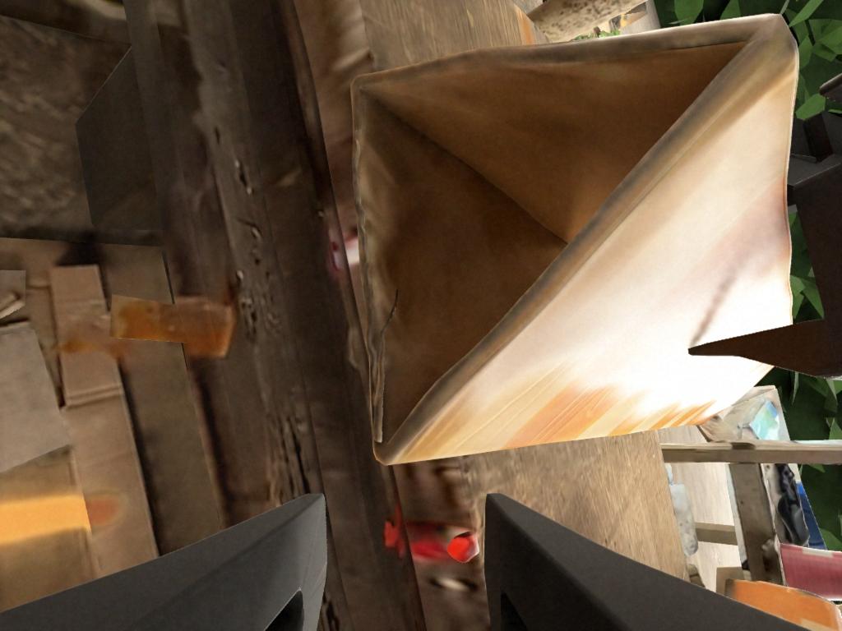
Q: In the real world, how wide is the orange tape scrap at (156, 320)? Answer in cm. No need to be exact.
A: Probably around 2 centimeters.
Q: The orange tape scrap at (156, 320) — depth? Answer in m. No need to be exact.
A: 0.23 meters or so.
